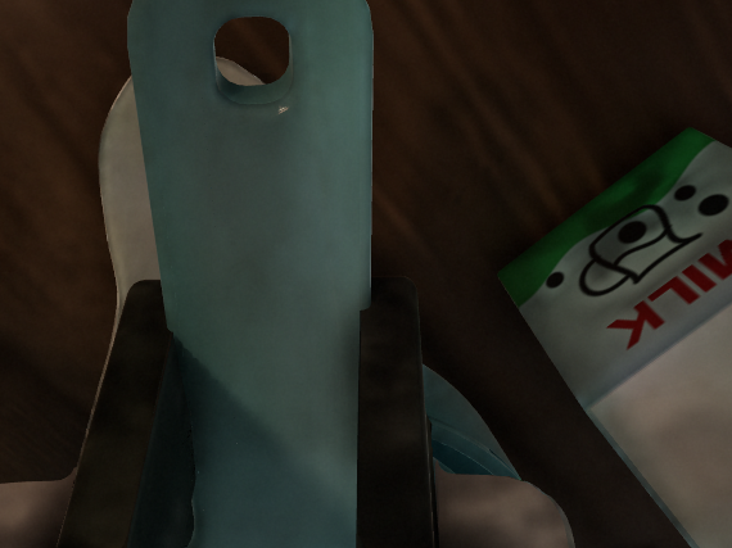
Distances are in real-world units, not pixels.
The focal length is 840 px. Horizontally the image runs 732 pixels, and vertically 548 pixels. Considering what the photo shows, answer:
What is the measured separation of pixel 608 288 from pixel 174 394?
3.64 inches

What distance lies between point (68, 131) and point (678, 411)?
0.397ft

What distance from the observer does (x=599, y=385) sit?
137 millimetres

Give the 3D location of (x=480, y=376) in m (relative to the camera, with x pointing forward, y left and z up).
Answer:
(0.196, -0.027, -0.024)

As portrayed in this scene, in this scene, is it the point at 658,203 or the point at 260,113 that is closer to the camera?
the point at 260,113

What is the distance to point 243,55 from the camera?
0.527 feet

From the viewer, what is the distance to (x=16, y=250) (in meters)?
0.171

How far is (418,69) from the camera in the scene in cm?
16.6

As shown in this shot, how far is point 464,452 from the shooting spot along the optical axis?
5.31 inches

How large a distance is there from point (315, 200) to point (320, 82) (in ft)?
0.040

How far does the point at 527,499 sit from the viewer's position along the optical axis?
7.6 cm

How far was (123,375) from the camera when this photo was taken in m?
0.084

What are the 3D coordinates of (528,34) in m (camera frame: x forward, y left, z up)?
(0.166, -0.032, 0.047)

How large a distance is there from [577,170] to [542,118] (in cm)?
1.4

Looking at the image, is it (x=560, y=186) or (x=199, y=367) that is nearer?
(x=199, y=367)

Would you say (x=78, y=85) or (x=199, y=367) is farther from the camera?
(x=78, y=85)

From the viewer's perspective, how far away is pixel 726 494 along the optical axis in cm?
12.7

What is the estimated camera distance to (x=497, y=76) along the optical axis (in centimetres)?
16.8

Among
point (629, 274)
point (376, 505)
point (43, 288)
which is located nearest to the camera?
point (376, 505)

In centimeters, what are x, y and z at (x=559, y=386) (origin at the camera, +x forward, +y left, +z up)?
(20.0, -4.6, -2.7)

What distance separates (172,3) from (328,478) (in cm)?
5.9

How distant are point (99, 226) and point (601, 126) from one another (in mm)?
105

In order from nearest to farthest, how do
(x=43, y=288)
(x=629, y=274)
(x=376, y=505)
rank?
(x=376, y=505) → (x=629, y=274) → (x=43, y=288)
